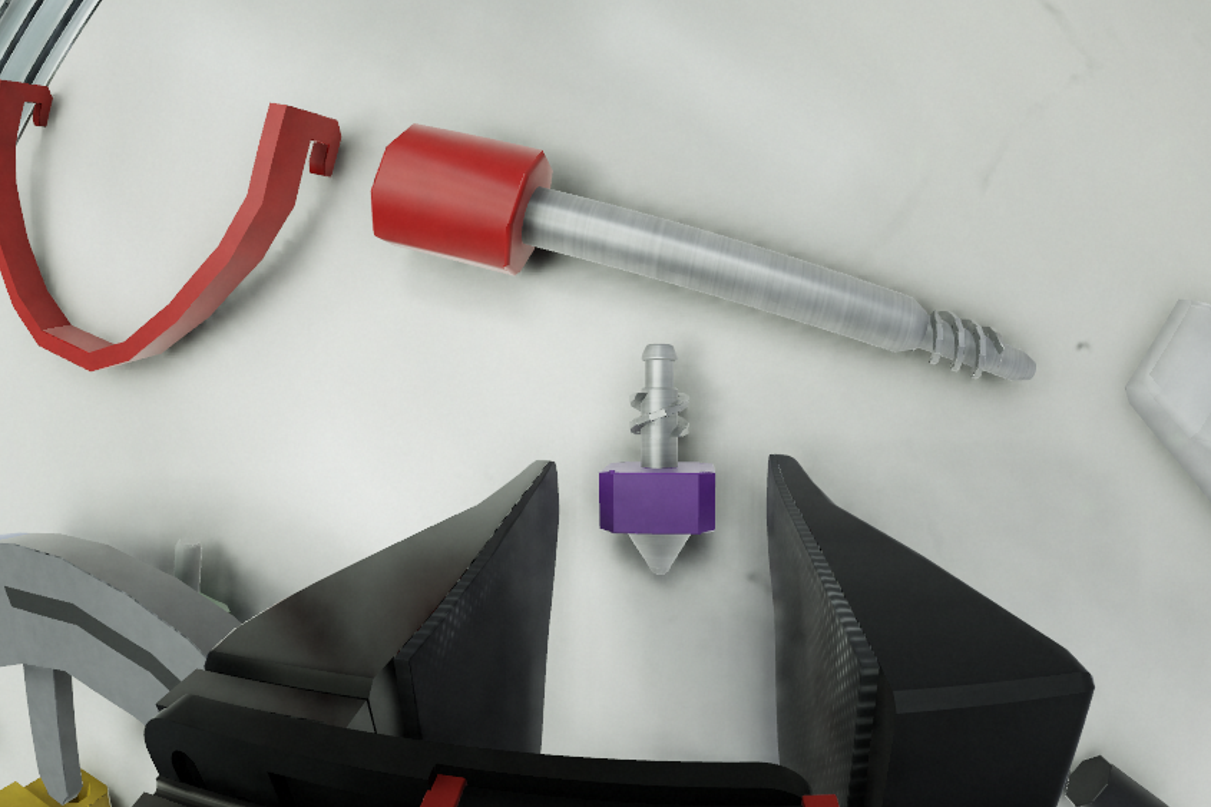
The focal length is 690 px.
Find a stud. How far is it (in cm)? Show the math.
Position in the image: (664, 521)
Edges: (657, 344), (657, 574)
Apparent size = 574 - 344 = 230 px
Physical size ≈ 4.3 cm
Depth = focal length * physical size / apparent size = 690 * 4.3 / 230 = 12.9 cm
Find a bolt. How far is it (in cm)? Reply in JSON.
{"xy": [414, 185], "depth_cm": 11.3}
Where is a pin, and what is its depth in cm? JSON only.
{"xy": [1128, 799], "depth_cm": 13.1}
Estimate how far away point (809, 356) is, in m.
0.14
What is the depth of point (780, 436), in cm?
14.1
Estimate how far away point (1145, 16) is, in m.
0.14
